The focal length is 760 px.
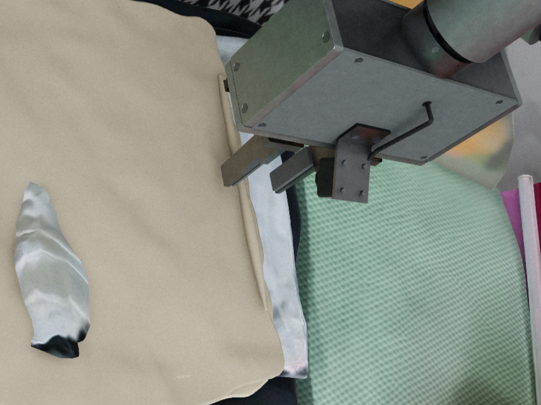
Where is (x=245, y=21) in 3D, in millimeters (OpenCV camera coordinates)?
(-22, -157, 662)

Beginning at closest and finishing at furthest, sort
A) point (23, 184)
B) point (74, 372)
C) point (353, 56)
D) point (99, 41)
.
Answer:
point (353, 56) < point (74, 372) < point (23, 184) < point (99, 41)

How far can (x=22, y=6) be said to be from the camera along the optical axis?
485 mm

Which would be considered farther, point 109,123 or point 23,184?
point 109,123

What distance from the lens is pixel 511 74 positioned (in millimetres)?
453

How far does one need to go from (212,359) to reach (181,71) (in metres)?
0.21

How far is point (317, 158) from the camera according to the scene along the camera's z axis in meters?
0.50

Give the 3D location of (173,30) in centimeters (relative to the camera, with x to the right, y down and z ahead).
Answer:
(-7.1, -12.6, 56.2)

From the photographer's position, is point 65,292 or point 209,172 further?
point 209,172

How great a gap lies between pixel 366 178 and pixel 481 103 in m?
0.08

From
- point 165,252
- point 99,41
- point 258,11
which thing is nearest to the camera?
point 165,252

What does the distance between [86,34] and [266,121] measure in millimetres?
170

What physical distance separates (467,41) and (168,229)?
216 mm

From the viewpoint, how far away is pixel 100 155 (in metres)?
0.47

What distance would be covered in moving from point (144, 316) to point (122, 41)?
0.644 feet

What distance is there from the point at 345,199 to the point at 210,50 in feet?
0.65

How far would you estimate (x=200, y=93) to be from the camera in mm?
550

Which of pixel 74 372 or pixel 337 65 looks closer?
pixel 337 65

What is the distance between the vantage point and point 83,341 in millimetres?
414

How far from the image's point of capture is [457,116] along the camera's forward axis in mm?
444

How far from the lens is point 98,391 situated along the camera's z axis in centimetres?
40.5

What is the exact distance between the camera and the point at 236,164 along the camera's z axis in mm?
499

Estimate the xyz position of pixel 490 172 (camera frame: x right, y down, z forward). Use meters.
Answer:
(0.272, -0.037, 0.939)
